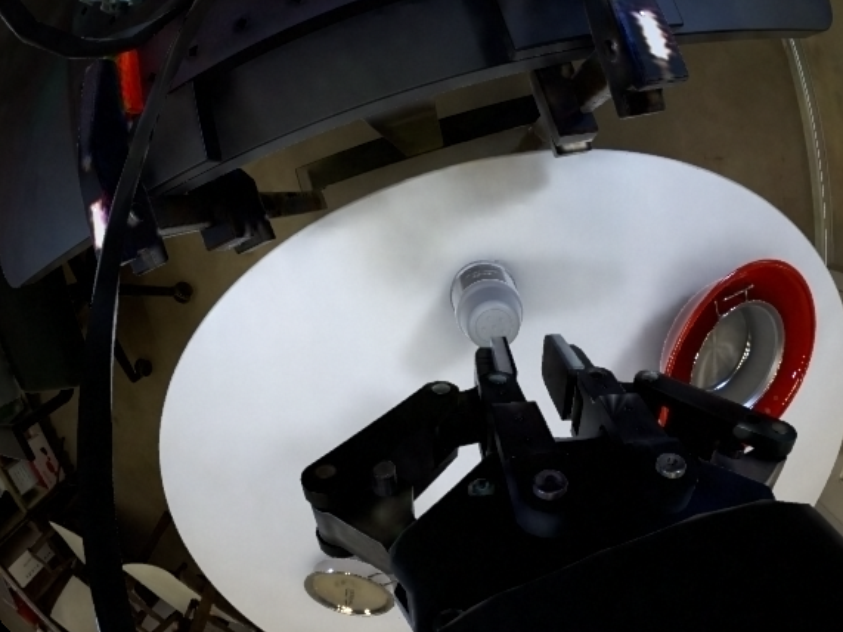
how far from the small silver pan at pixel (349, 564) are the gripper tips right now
Around 333 millimeters.
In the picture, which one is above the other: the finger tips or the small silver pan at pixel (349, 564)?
The finger tips.
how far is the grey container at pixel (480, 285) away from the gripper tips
Around 58 millimeters.
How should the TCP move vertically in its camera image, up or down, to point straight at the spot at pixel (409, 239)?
Up.
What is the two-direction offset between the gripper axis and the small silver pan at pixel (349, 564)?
Left by 131 millimeters / down by 293 millimeters.
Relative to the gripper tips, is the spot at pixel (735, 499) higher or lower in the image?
Lower.
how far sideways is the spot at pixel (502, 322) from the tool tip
Left by 5 millimeters.
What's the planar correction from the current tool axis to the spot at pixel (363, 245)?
Left by 91 millimeters / up by 32 millimeters.
